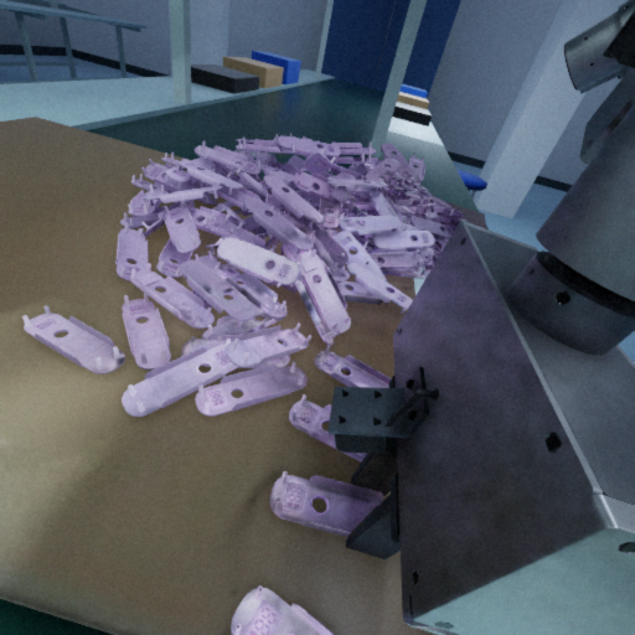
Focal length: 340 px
Operator: Compare the pink plastic faceplate at (341,516) with point (583,551): which one is closer to the camera?
Robot: Point (583,551)
Operator: Compare point (151,123) with point (378,180): which one is closer to the camera?
Robot: Point (378,180)
Operator: Compare point (416,316) with point (24,114): which one is closer to the camera?
Robot: Point (416,316)
Operator: Compare point (56,550) with point (44,368): which one is closer to the camera?
Robot: Point (56,550)
Operator: Distance of point (378,180) relative to the pink plastic faceplate at (341,516)?
Robot: About 45.6cm
Operator: Measure point (416,316) to point (583,551), straight line.
Robot: About 13.6cm
